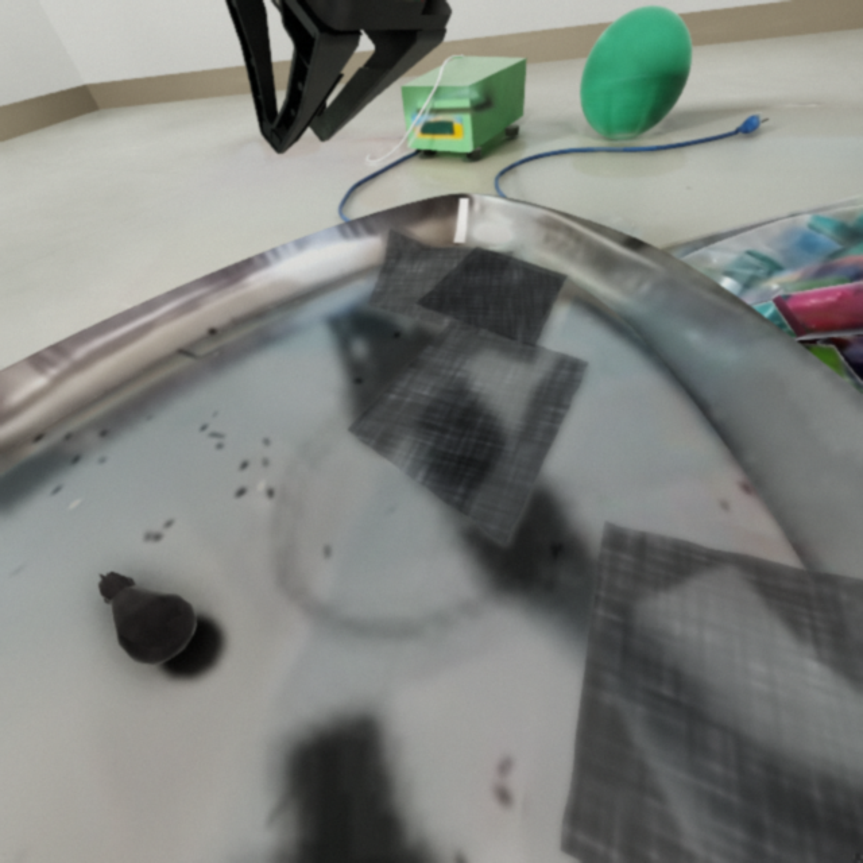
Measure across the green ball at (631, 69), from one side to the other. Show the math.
Physical size ≈ 17.4 cm
Opposite edges: (591, 50), (680, 94)
Size in pixels = √((680 - 591)² + (94 - 50)²) = 99 px
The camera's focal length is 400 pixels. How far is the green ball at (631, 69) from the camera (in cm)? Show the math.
Depth = focal length × physical size / size in pixels = 400 × 17.4 / 99 = 70.3 cm
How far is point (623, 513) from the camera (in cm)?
8.6
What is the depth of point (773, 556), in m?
0.077
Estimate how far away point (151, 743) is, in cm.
6.5
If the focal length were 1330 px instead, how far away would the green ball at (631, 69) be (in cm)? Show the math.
Depth = focal length × physical size / size in pixels = 1330 × 17.4 / 99 = 233.8 cm
